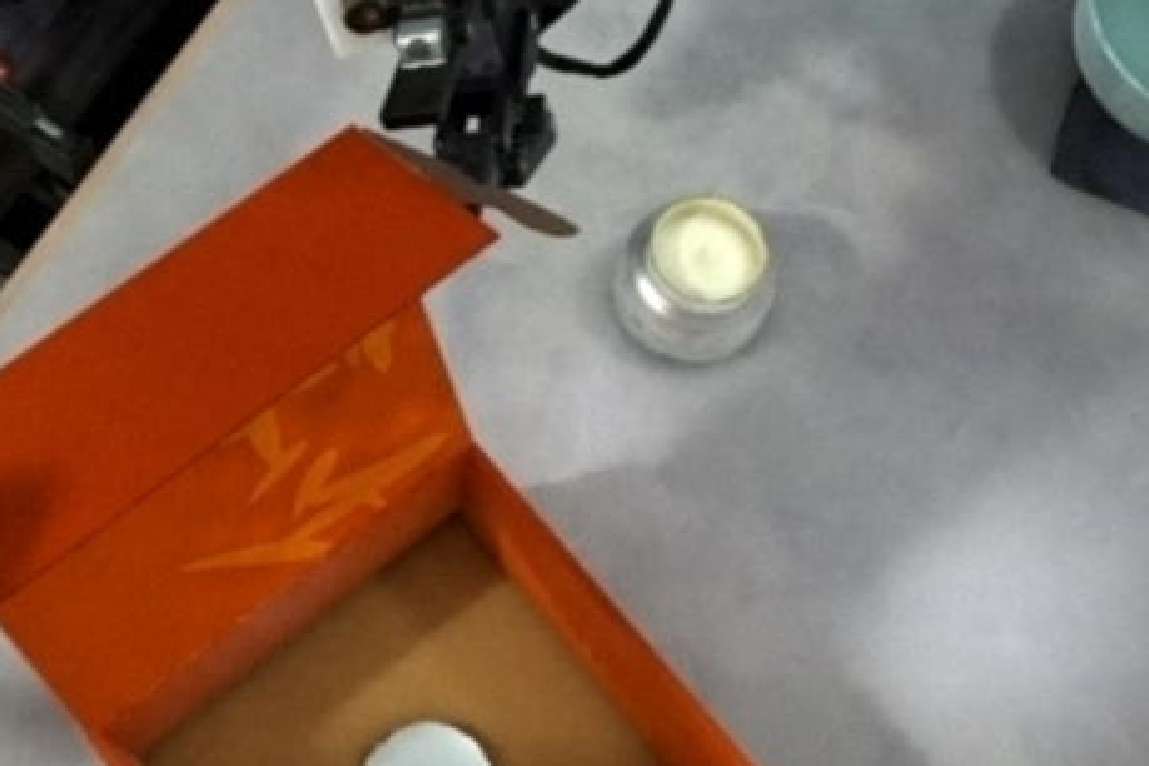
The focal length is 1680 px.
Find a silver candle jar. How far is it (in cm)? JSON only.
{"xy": [682, 269], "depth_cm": 85.2}
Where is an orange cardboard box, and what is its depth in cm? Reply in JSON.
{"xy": [311, 534], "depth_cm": 72.7}
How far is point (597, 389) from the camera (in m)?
0.874
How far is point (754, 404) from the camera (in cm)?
87.0
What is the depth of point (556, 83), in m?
0.945
